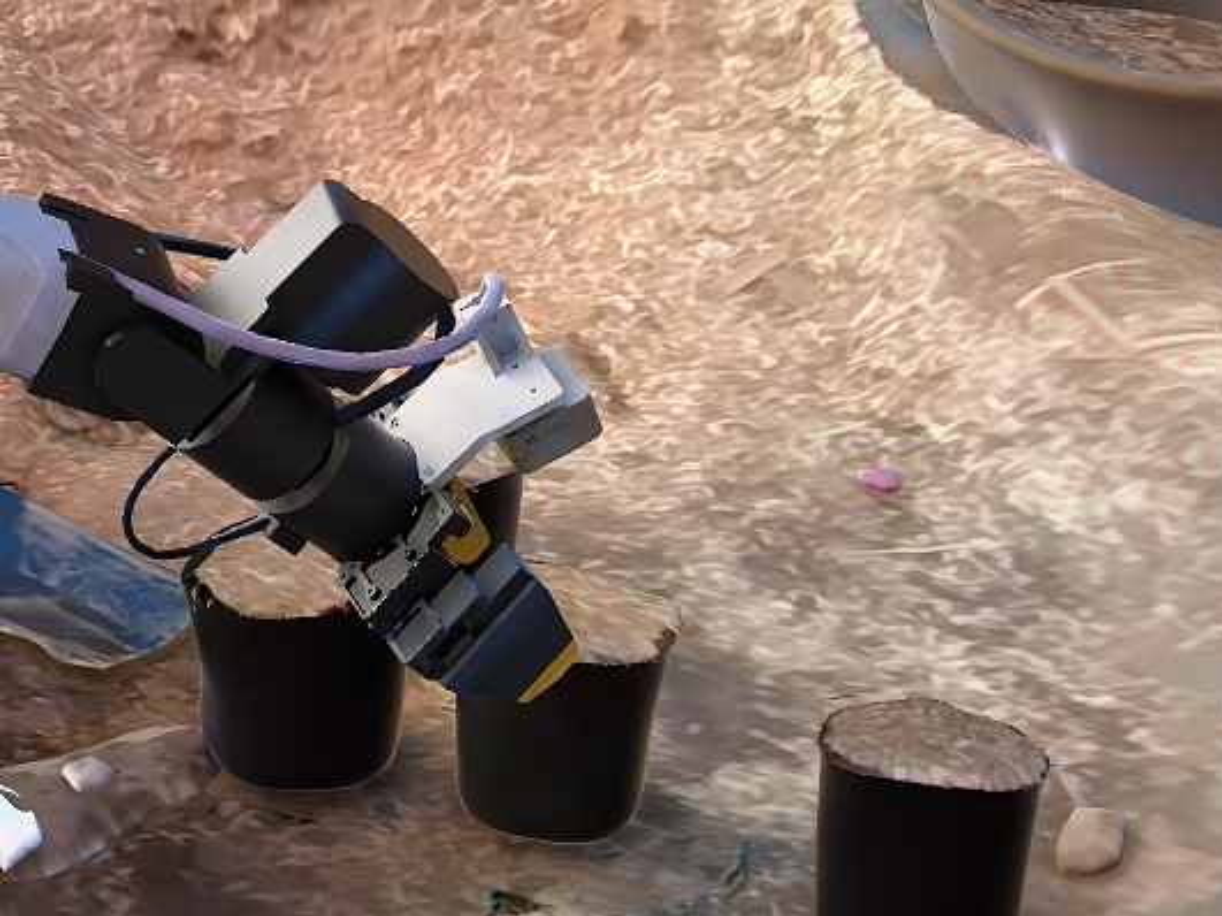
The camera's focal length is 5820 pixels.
How far does the small tan chunk at [1098, 841] sit from the filled black container at [900, 836]? 0.16 m
Teleop here, how wide is the small tan chunk so I can set the jaws? 0.03 m
What is the depth value of the flat stone at [169, 779]? 2.63 m
What distance is the small tan chunk from the camera at? 2.62 m
